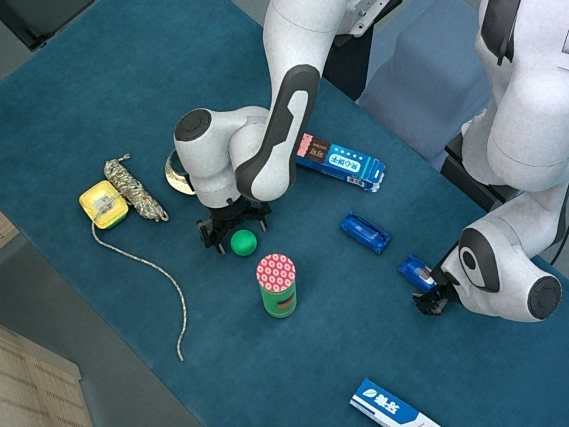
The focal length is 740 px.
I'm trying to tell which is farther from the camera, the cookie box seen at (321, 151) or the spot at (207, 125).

the cookie box seen at (321, 151)

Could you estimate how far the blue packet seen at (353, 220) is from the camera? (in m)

1.49 meters

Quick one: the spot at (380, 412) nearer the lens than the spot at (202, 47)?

yes

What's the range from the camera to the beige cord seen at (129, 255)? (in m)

1.51 meters

